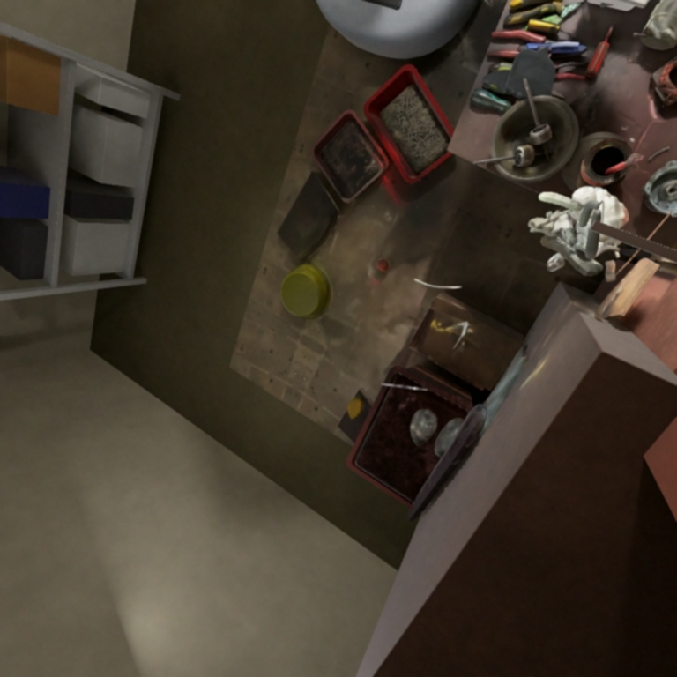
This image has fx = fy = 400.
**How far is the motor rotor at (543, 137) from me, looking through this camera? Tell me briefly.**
Depth: 0.92 m.

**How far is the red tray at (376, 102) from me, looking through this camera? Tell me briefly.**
Depth: 1.54 m.

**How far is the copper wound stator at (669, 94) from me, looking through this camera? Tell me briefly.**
Depth: 0.83 m.

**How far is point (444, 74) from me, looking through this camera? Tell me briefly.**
Depth: 1.49 m.

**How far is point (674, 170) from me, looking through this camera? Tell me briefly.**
Depth: 0.85 m.

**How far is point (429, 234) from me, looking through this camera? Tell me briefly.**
Depth: 1.64 m.

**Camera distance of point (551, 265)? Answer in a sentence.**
The depth is 1.02 m.

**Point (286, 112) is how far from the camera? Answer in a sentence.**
Point (286, 112) sits about 1.79 m away.

